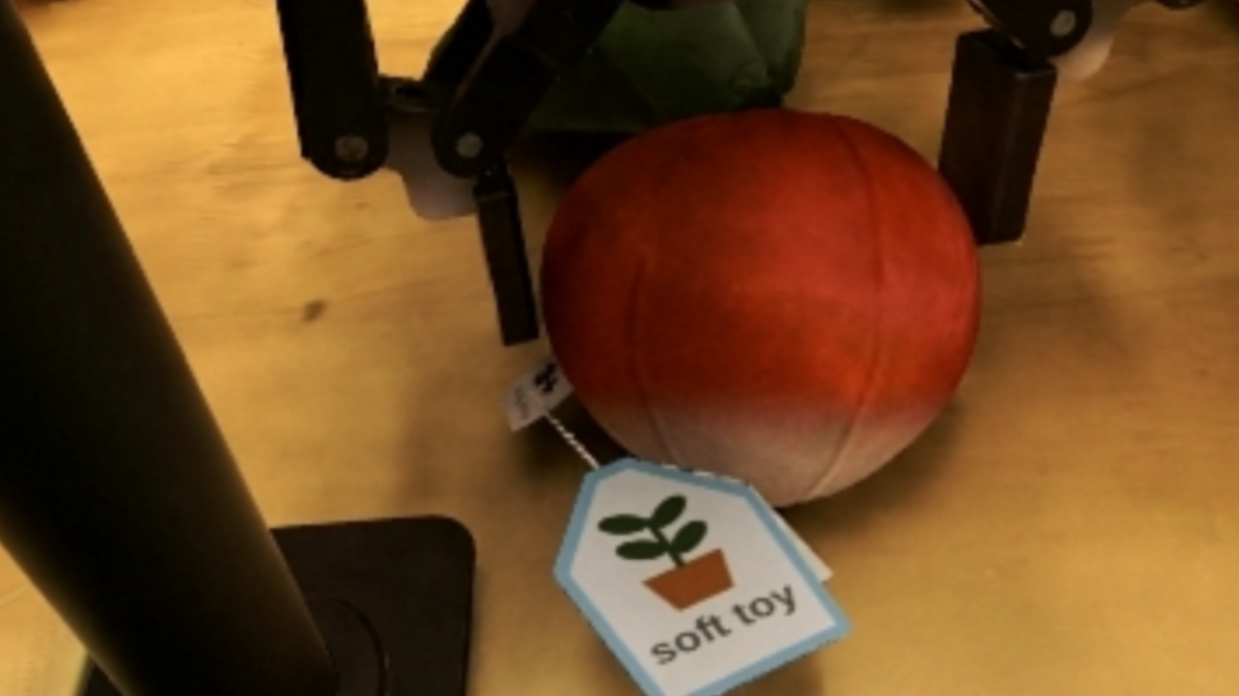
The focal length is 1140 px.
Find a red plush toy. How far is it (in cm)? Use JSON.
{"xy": [757, 257], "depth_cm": 18.6}
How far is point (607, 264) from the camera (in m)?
0.198
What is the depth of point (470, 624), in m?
0.210
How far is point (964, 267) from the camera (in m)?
0.197
